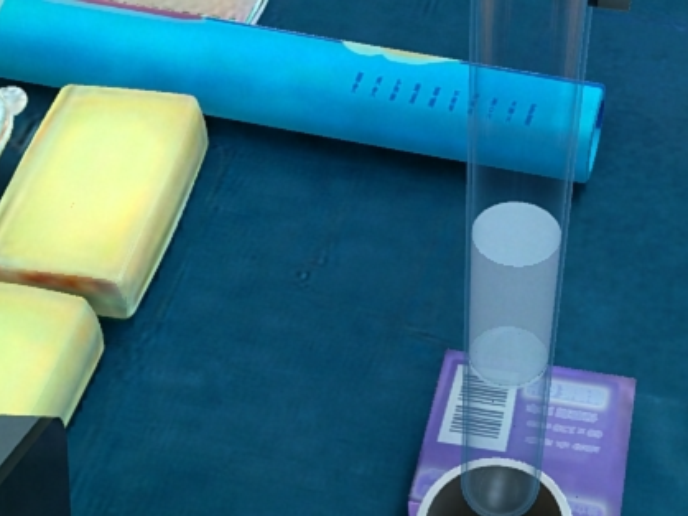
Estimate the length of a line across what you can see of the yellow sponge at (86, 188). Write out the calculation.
Physical size ≈ 7.5 cm
Edge pixels: (22, 158), (174, 230)
Size in pixels = sqrt((174 - 22)^2 + (230 - 158)^2) = 168 px
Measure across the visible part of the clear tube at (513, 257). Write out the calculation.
Physical size ≈ 2.0 cm
Edge pixels: (465, 255), (564, 261)
Size in pixels = sqrt((564 - 465)^2 + (261 - 255)^2) = 99 px
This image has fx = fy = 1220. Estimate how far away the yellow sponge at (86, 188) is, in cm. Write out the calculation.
Depth = focal length * physical size / size in pixels = 1220 * 7.5 / 168 = 54.5 cm
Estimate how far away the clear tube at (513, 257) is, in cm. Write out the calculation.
Depth = focal length * physical size / size in pixels = 1220 * 2.0 / 99 = 24.6 cm
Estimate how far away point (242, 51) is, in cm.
55.8
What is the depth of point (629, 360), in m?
0.500
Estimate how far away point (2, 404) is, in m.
0.448
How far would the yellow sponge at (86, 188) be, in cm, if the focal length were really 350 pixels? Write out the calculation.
Depth = focal length * physical size / size in pixels = 350 * 7.5 / 168 = 15.6 cm
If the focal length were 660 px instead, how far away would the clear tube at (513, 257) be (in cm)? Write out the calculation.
Depth = focal length * physical size / size in pixels = 660 * 2.0 / 99 = 13.3 cm
